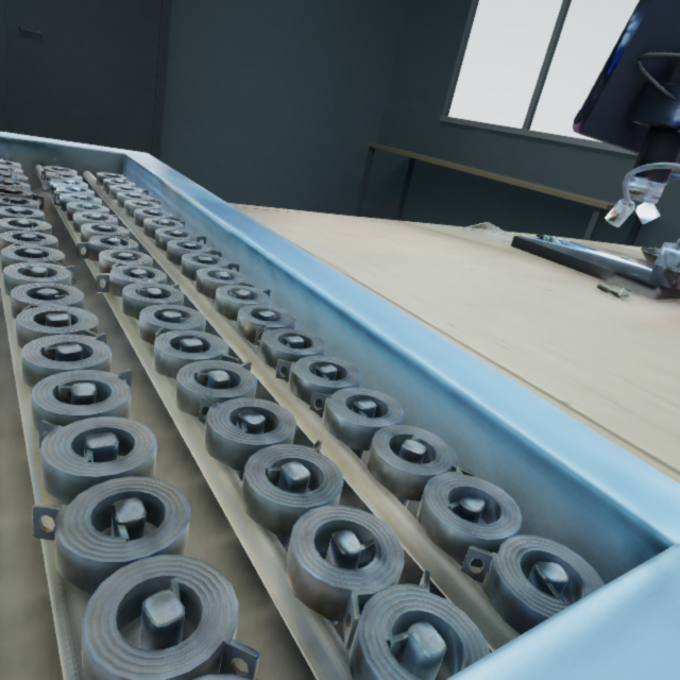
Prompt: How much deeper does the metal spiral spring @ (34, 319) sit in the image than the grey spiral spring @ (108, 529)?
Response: Approx. 5.7 cm.

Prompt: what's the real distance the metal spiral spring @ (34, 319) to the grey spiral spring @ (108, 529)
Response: Approx. 8.5 cm.

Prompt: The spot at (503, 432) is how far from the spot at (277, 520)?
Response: Approx. 6.2 cm.

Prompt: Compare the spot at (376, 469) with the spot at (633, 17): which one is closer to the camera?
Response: The spot at (376, 469).

